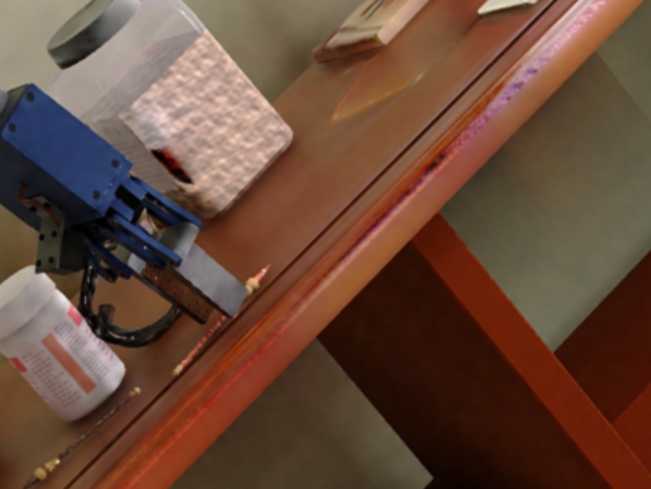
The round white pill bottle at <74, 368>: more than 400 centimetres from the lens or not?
no
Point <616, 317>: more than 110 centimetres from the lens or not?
yes
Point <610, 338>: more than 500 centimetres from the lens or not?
no
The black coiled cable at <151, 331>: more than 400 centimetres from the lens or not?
no
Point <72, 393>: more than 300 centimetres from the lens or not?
no
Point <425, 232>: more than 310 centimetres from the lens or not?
no
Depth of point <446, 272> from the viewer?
~187 centimetres
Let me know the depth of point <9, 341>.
~180 centimetres
